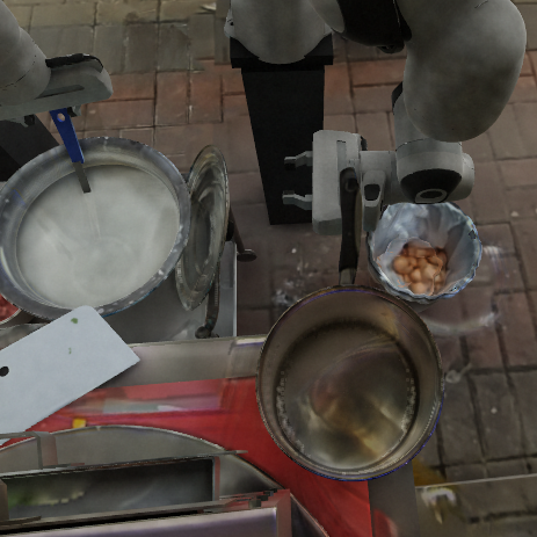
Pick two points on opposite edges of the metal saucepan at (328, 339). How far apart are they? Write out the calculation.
Physical size ~ 15.7 cm
Opposite edges: (256, 373), (405, 303)
Size in pixels = sqrt((405 - 256)**2 + (373 - 303)**2) = 165 px
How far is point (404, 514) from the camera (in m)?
0.561
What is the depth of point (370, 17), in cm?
43.6
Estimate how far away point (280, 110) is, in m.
1.057
